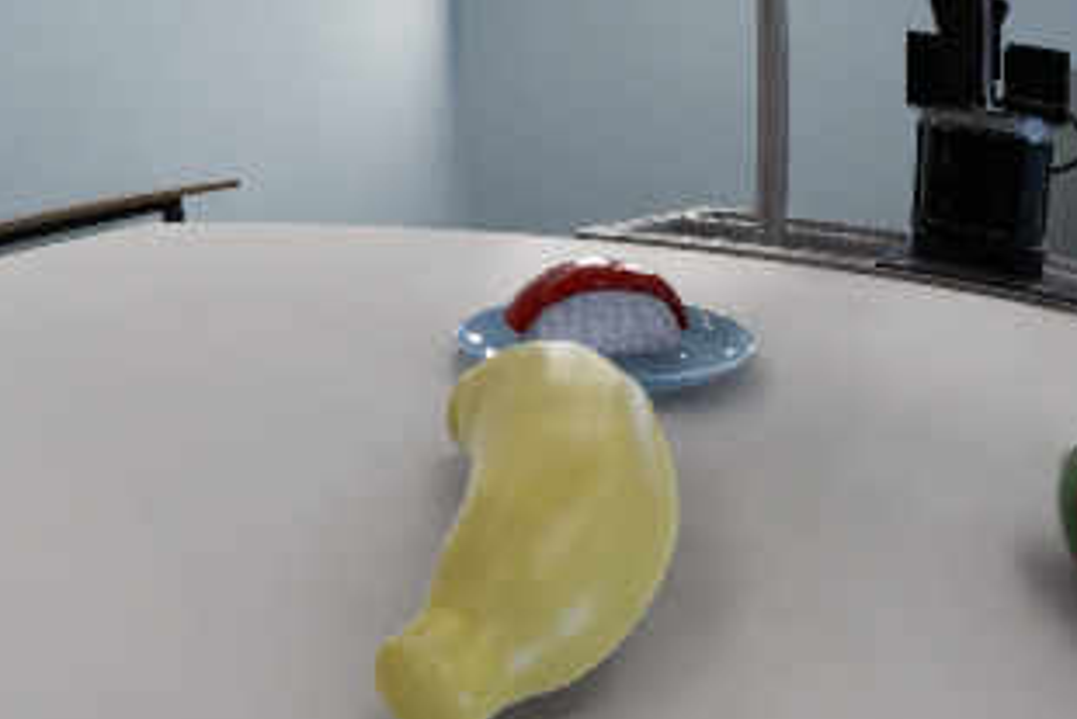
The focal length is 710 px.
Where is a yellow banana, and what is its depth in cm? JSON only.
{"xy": [585, 536], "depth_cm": 7.8}
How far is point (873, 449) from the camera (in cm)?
15.3
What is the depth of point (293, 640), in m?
0.10
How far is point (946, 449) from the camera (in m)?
0.15
